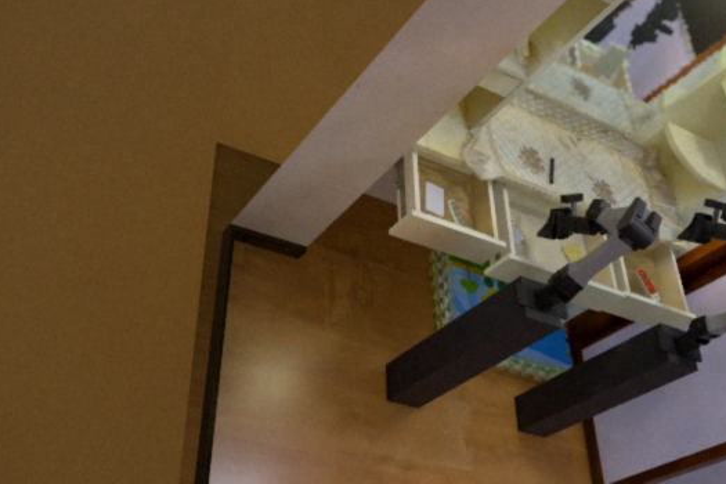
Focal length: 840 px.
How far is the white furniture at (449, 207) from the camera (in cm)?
274.6
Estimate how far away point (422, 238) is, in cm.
259.5
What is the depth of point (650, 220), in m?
2.356
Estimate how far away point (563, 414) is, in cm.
312.2
